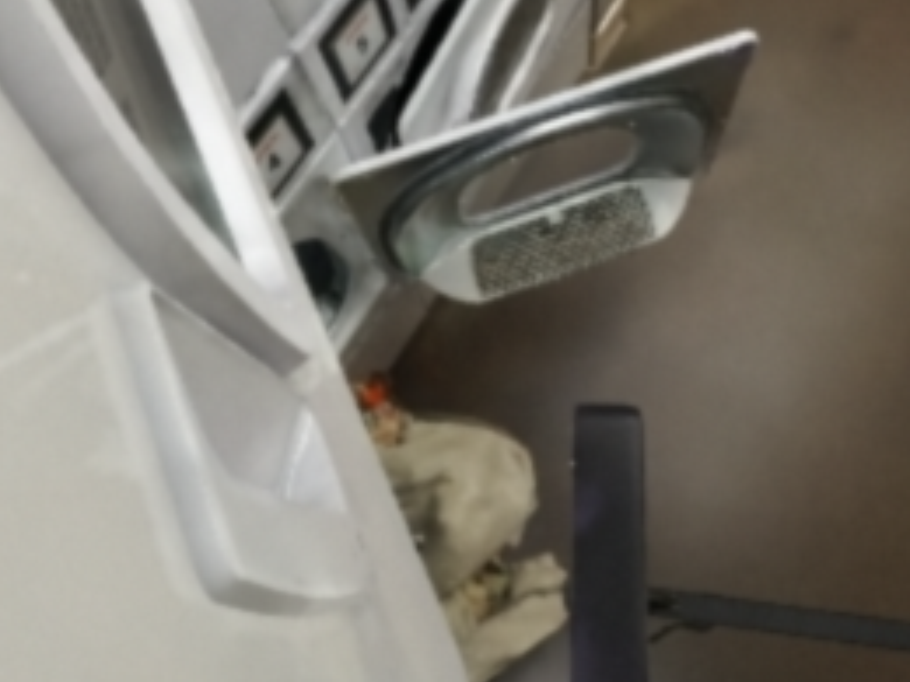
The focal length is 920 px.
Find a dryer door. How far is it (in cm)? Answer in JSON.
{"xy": [670, 103], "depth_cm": 124.7}
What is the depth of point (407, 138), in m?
1.19
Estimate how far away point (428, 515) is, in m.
1.55
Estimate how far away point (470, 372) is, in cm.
195.7
